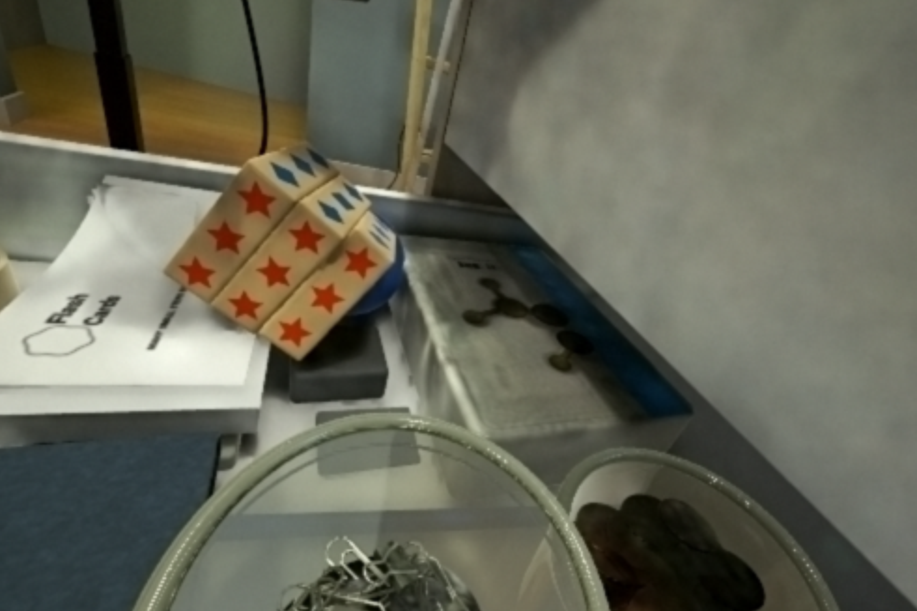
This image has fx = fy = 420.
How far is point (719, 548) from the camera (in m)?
0.128
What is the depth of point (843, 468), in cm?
7.2
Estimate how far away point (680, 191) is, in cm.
10.3
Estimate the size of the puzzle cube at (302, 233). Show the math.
True span: about 7.4 cm
Edges: (235, 321), (345, 179)
Span in the image = sqrt((345 - 235)^2 + (321 - 179)^2) = 180 px
